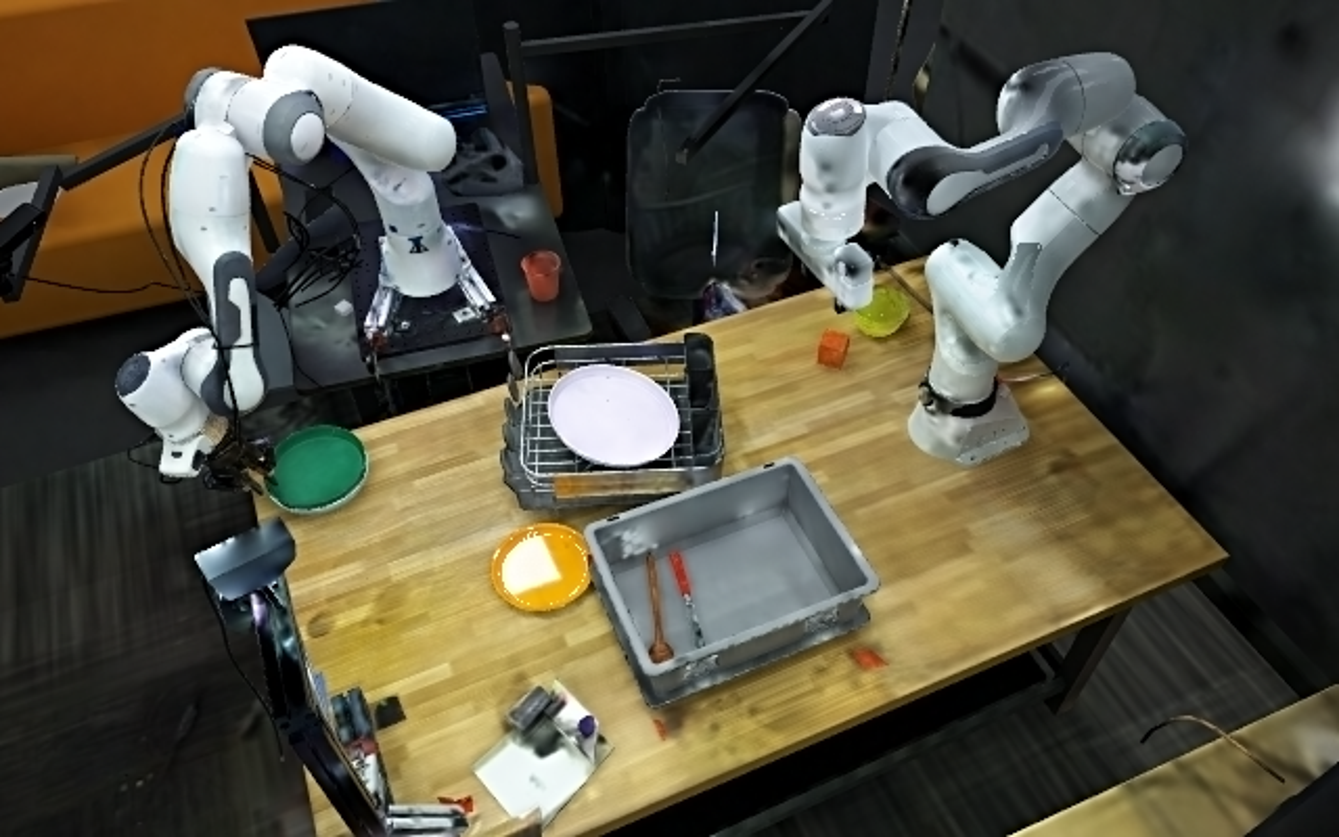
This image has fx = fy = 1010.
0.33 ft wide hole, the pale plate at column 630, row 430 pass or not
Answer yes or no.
no
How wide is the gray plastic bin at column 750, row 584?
1.3 ft
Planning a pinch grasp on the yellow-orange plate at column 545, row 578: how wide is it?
0.5 ft
